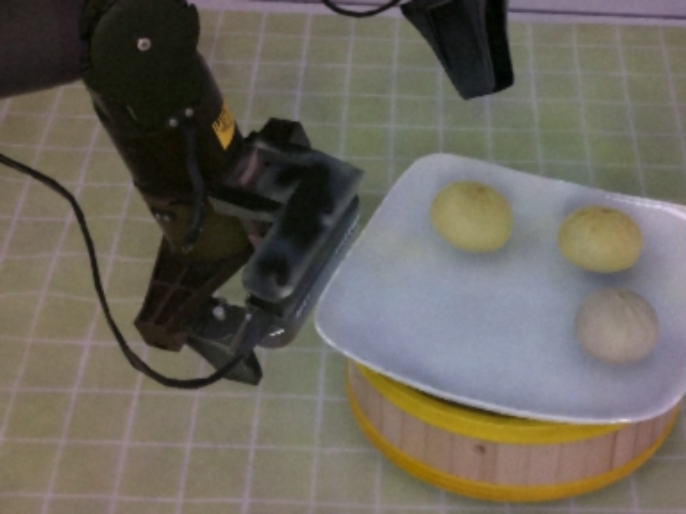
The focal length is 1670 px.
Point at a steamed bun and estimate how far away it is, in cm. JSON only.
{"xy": [635, 325], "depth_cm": 99.3}
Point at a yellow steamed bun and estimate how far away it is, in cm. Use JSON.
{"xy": [460, 223], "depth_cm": 107.5}
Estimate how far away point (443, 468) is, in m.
1.008
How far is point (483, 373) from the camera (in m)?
1.002
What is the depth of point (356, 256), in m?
1.071
